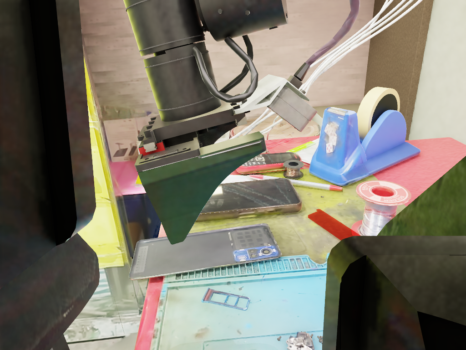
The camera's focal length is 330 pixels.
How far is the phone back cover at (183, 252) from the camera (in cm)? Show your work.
Real span ≈ 15.6 cm
Edges: (132, 260), (275, 239)
Span in the image = √((275 - 132)² + (260 - 239)²) = 145 px
Depth = focal length × real span / span in the image = 330 × 15.6 / 145 = 35.5 cm
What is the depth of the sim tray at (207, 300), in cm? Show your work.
Real span ≈ 4.2 cm
Edges: (204, 294), (249, 303)
Span in the image = √((249 - 204)² + (303 - 294)²) = 46 px
Depth = focal length × real span / span in the image = 330 × 4.2 / 46 = 30.1 cm
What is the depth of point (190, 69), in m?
0.270
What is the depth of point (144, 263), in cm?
34.8
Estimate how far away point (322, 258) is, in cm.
34.8
